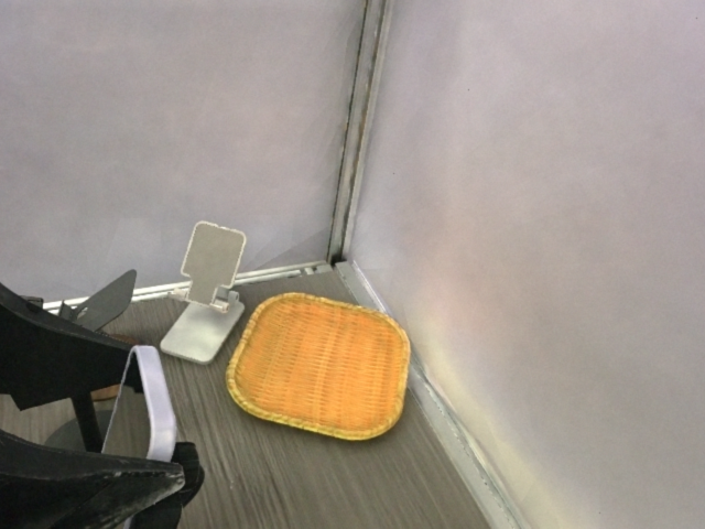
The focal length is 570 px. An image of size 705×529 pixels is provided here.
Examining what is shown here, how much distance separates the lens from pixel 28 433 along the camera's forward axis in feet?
1.839

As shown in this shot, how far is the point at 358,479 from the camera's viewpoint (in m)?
0.577

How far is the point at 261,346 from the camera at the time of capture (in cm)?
69.1

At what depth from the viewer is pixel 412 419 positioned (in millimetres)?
645

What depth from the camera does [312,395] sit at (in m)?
0.647

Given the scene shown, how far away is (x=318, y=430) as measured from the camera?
58.6 centimetres

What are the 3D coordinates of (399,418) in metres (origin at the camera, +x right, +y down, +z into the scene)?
(0.053, 0.174, 0.644)

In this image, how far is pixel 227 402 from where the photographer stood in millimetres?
624

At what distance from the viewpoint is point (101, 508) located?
0.263m

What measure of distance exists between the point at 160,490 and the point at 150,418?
1.44 inches

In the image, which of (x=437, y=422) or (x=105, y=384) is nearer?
(x=105, y=384)

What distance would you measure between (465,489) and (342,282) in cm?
33.3

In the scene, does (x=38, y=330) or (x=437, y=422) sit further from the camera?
(x=437, y=422)

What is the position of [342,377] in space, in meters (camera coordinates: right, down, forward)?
(-0.013, 0.134, 0.673)

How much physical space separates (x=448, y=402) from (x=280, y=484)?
0.753 ft

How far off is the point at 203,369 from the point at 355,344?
0.619ft

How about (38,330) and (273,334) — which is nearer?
(38,330)
